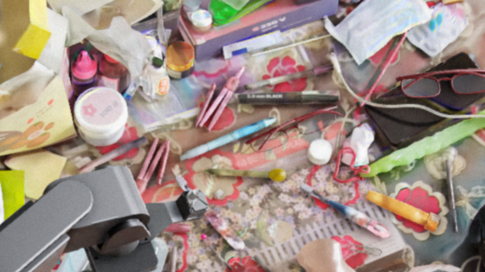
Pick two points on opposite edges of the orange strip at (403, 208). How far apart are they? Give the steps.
Actual size: about 9.7 cm
Opposite edges: (369, 191), (437, 225)
Apparent size = sqrt((437 - 369)^2 + (225 - 191)^2) = 76 px
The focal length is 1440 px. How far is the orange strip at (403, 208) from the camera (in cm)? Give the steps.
Distance from the camera = focal length * actual size / apparent size = 1440 * 9.7 / 76 = 183.8 cm
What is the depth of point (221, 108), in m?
1.931
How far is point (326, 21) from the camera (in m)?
2.002
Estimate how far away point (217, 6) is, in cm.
193.0
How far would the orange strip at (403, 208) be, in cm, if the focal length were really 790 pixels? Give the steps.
Distance from the camera = focal length * actual size / apparent size = 790 * 9.7 / 76 = 100.8 cm
